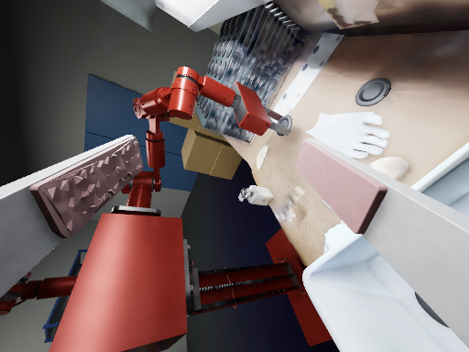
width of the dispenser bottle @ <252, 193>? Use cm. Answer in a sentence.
The dispenser bottle @ <252, 193> is approximately 6.6 centimetres in width.
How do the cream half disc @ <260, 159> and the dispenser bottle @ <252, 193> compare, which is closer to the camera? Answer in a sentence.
Comparing the cream half disc @ <260, 159> with the dispenser bottle @ <252, 193>, the nearer to the camera is the dispenser bottle.
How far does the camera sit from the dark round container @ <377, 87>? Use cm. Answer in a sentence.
Relative to the camera, the dark round container @ <377, 87> sits at a depth of 37.4 centimetres.
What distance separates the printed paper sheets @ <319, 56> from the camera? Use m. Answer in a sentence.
The camera sees the printed paper sheets @ <319, 56> at a depth of 0.537 metres.
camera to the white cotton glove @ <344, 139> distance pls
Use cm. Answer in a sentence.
The range from the camera to the white cotton glove @ <344, 139> is 40.9 centimetres.
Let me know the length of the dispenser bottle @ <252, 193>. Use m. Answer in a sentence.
Based on the photo, the length of the dispenser bottle @ <252, 193> is estimated at 0.120 metres.
